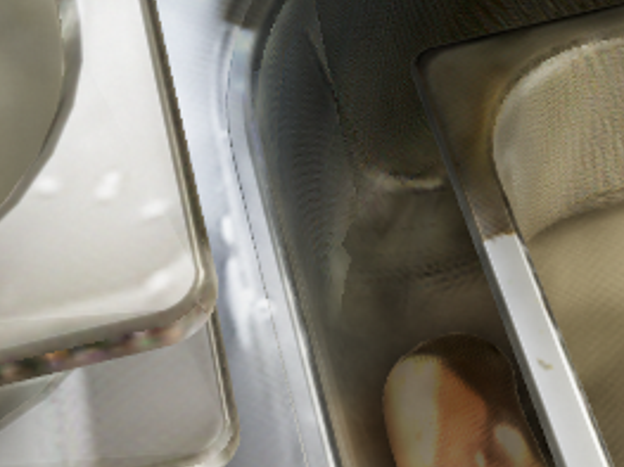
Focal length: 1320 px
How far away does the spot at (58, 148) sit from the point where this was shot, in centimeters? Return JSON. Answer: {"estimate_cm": 15.5}
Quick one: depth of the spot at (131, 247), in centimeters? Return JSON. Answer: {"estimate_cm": 14.7}
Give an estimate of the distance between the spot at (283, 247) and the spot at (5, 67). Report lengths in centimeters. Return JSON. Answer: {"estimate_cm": 7.7}
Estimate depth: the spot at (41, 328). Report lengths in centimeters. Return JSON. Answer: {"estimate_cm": 14.2}
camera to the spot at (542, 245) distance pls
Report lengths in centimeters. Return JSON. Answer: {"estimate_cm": 44.0}
